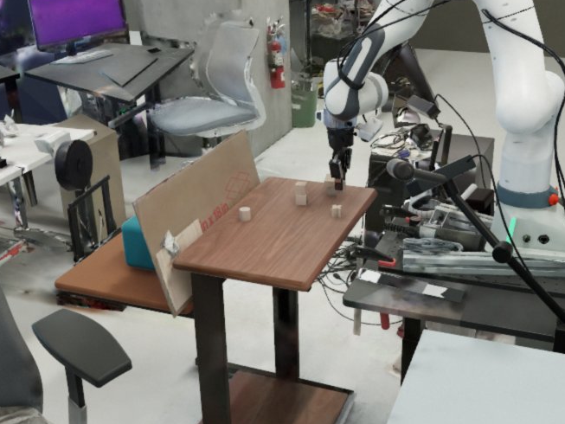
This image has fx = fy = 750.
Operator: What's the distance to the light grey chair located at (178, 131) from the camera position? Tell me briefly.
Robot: I'd say 390 cm.
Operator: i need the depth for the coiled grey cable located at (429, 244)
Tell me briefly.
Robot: I'd estimate 171 cm.
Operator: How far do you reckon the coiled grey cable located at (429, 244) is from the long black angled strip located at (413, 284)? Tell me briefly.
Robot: 10 cm
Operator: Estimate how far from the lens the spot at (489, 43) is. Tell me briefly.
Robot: 160 cm or so.
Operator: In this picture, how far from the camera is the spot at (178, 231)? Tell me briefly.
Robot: It's about 187 cm away.
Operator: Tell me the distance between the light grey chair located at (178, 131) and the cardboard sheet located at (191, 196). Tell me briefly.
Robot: Somewhere around 203 cm.
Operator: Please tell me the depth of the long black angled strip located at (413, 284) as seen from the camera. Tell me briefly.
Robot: That's 167 cm.
